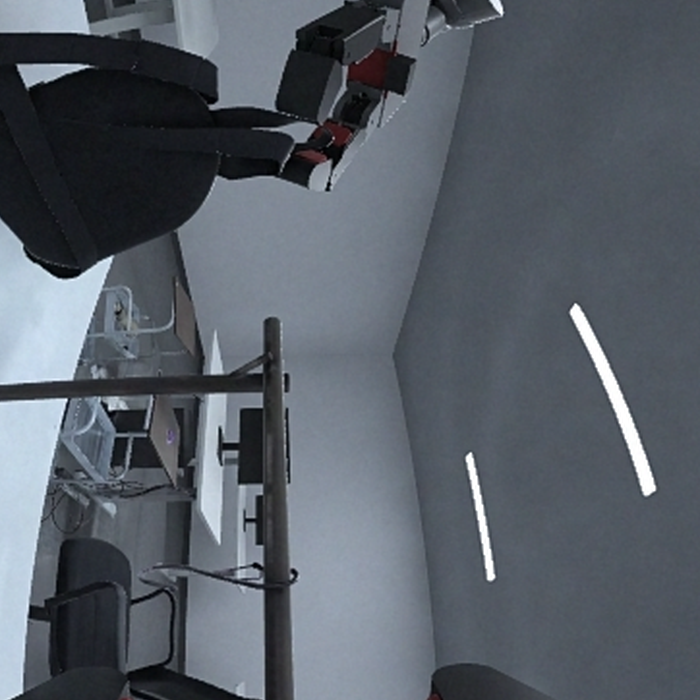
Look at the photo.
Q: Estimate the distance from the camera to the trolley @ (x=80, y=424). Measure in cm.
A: 143.6cm
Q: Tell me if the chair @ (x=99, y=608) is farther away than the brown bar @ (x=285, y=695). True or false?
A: true
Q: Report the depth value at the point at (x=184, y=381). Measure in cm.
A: 32.5cm
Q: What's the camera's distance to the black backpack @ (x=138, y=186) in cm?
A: 33.7cm
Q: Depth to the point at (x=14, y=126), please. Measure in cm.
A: 24.4cm
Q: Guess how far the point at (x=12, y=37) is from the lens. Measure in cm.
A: 18.2cm
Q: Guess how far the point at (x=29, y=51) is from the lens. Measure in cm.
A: 19.3cm
